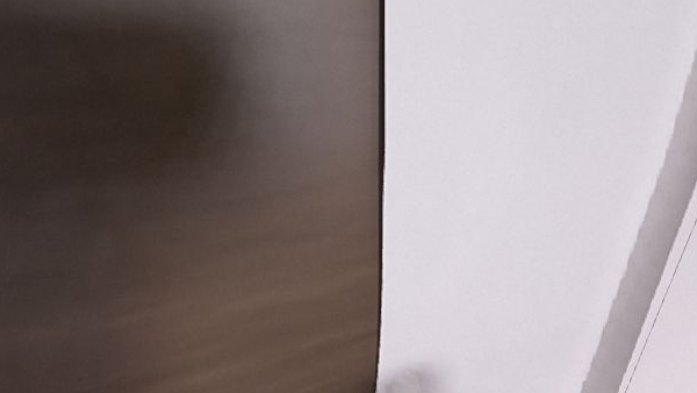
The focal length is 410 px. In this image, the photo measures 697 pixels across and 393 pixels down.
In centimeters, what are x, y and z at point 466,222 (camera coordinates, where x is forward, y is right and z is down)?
(8.5, 2.7, 0.5)

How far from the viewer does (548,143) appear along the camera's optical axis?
0.082 m

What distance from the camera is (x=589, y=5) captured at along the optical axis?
7.3cm

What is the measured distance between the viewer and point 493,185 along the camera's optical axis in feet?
0.273

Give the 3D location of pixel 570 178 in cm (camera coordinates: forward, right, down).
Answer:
(8.8, 5.1, -0.4)

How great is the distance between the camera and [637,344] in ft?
0.345

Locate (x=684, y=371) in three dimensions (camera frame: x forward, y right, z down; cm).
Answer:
(12.8, 11.2, 5.7)

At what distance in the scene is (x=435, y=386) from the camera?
0.104m

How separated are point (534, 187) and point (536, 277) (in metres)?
0.025

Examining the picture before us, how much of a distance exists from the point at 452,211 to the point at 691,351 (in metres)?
0.107

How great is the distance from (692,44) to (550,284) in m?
0.061

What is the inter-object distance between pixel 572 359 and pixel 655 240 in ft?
0.135

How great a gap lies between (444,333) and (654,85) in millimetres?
72

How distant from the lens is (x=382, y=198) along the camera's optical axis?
0.258ft

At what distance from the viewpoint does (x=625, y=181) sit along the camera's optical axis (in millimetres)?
93

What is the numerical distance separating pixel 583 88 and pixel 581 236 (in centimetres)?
3.6

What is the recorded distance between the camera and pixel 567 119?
0.267 feet

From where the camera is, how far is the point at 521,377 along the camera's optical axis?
113 millimetres
